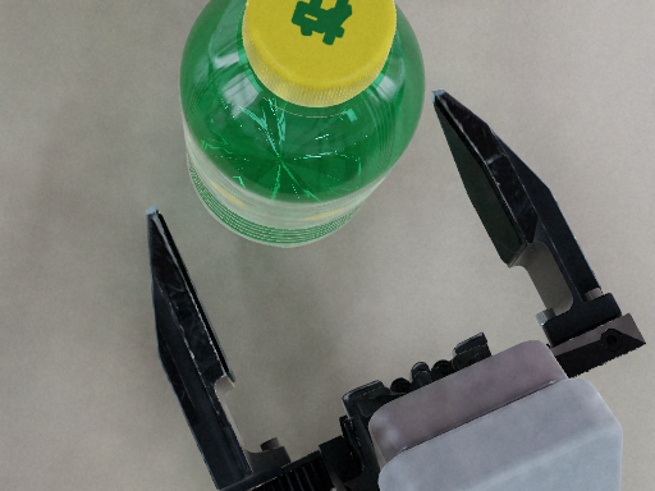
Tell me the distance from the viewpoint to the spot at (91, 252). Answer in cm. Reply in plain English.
The spot at (91, 252) is at a depth of 38.4 cm.
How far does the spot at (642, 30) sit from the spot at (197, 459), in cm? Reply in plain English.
A string stretched from the spot at (197, 459) to the spot at (642, 30) would measure 20.4 cm.
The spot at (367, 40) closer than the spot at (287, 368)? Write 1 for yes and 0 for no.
1
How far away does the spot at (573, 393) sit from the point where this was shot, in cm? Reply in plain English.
The camera sees the spot at (573, 393) at a depth of 23.8 cm.
